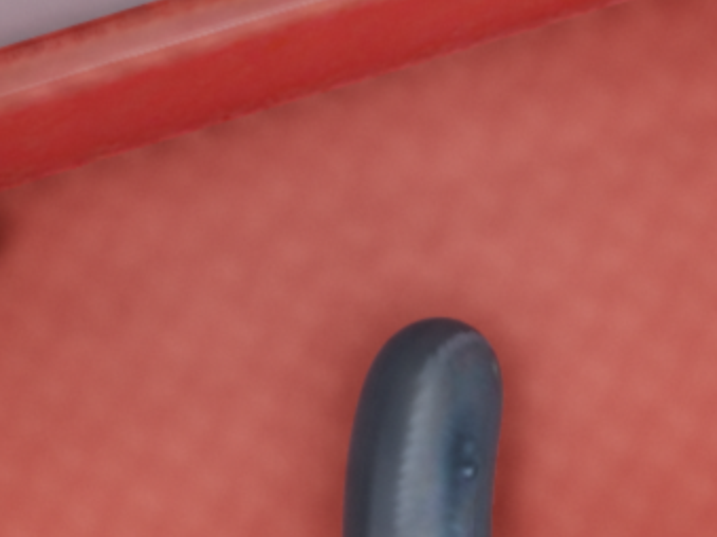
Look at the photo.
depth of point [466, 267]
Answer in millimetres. Around 187 millimetres.
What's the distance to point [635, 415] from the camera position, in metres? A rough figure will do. Maybe 0.18 metres.
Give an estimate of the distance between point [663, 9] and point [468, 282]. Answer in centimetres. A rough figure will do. ~6 centimetres
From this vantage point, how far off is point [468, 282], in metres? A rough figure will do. Around 0.19 metres.
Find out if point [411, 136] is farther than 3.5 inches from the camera yes
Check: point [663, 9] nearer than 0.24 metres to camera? yes
